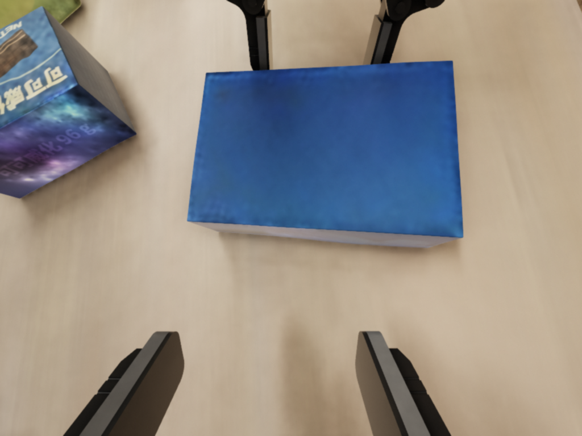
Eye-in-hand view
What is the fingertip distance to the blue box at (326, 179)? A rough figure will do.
Estimated at 9 cm.
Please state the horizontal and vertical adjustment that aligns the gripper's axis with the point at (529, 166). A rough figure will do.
Move 17 cm to the right and 6 cm up.
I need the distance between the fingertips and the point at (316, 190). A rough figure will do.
About 8 cm straight-line.
